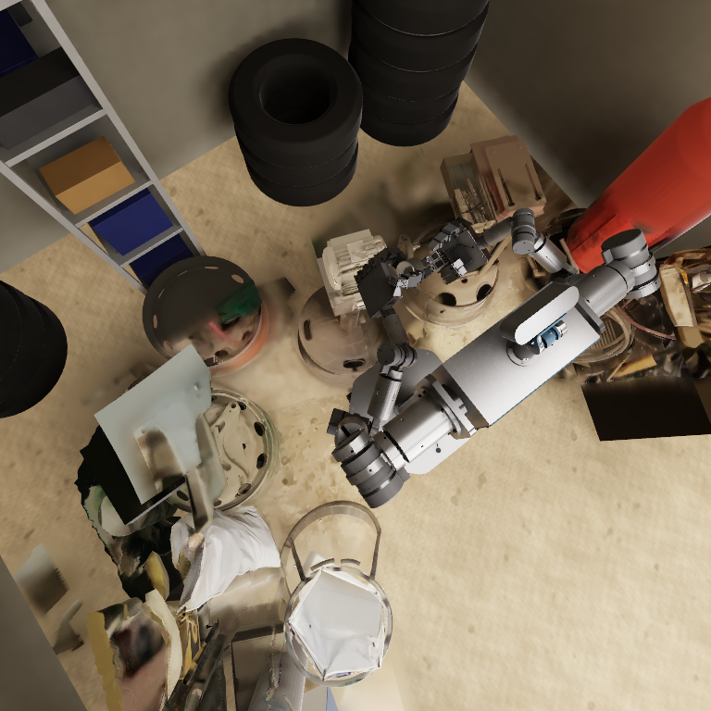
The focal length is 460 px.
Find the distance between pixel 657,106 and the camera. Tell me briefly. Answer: 2.30 meters from the camera.
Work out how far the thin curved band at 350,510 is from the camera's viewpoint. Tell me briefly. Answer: Somewhere near 2.64 meters.
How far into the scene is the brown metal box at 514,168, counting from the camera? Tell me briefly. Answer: Depth: 1.90 meters.
